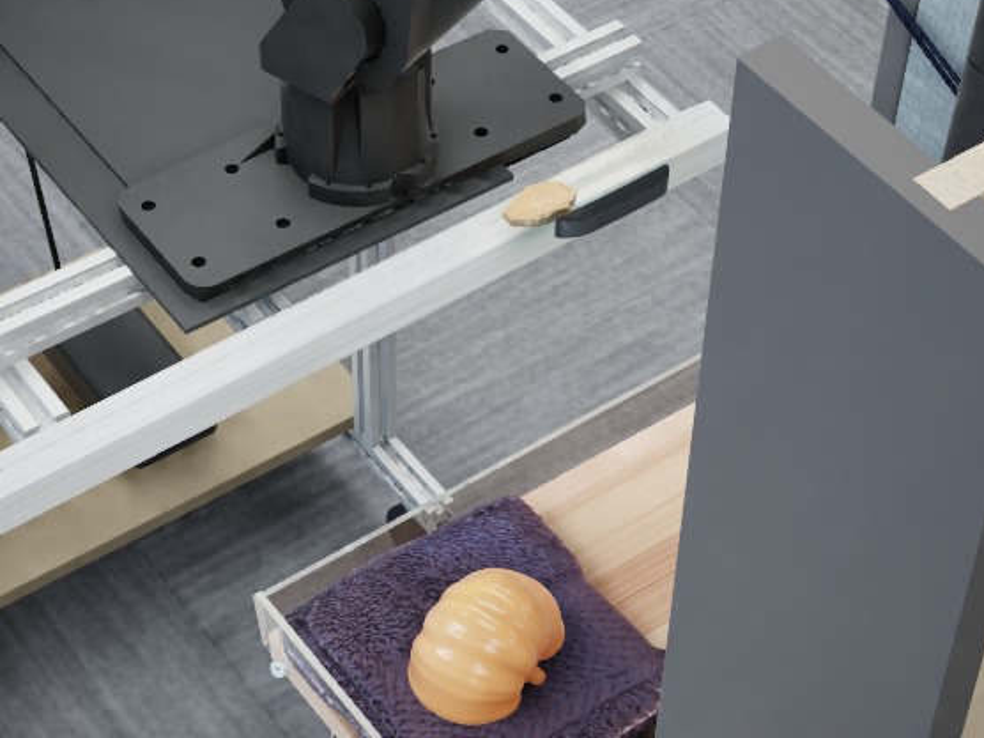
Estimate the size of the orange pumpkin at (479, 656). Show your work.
Actual size ≈ 5.8 cm
Endpoints: (447, 719), (523, 574)
Size in pixels = √((523 − 447)² + (719 − 574)²) = 164 px
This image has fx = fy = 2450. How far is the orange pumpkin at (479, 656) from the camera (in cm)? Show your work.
Distance from the camera = focal length × actual size ÷ size in pixels = 2450 × 5.8 ÷ 164 = 86.6 cm
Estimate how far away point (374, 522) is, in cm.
160.4
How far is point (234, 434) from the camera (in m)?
1.536
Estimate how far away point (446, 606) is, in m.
0.848
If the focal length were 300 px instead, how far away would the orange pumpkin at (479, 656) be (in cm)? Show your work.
Distance from the camera = focal length × actual size ÷ size in pixels = 300 × 5.8 ÷ 164 = 10.6 cm
